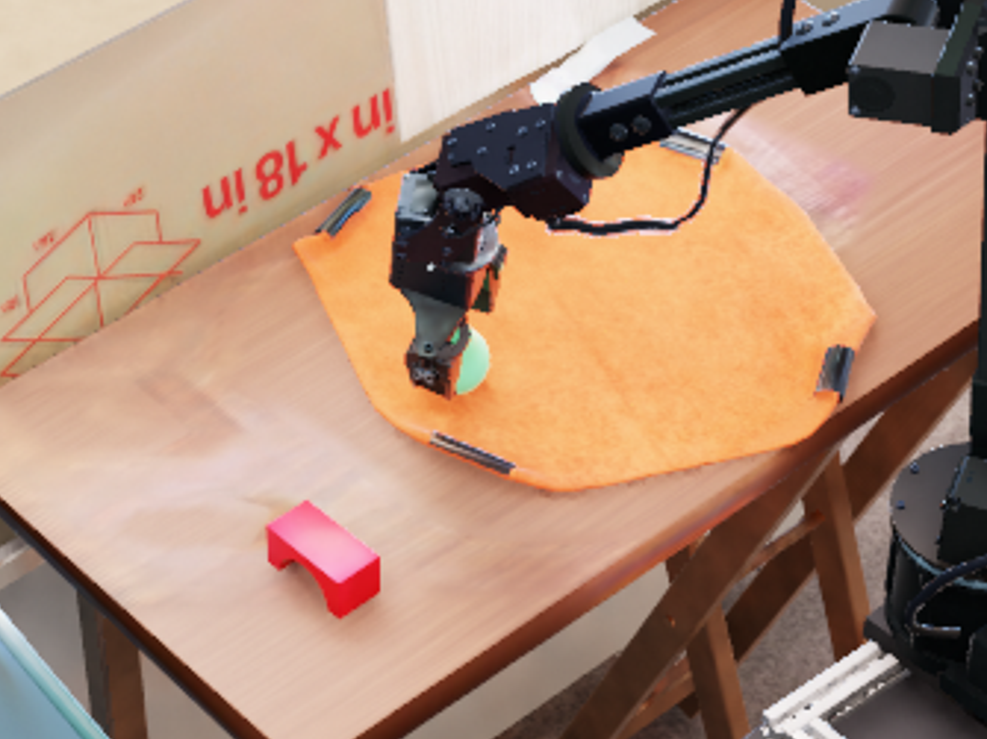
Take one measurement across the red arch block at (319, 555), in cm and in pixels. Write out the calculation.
Real span ~ 6.7 cm
Edges: (274, 518), (371, 597)
Span in the image = sqrt((371 - 274)**2 + (597 - 518)**2) = 125 px
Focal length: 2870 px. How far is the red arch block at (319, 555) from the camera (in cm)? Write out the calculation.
Depth = focal length * real span / span in the image = 2870 * 6.7 / 125 = 153.8 cm
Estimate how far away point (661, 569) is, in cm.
231.2
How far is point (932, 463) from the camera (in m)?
1.481
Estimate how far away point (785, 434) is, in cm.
158.8
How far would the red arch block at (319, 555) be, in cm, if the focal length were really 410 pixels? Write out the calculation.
Depth = focal length * real span / span in the image = 410 * 6.7 / 125 = 22.0 cm
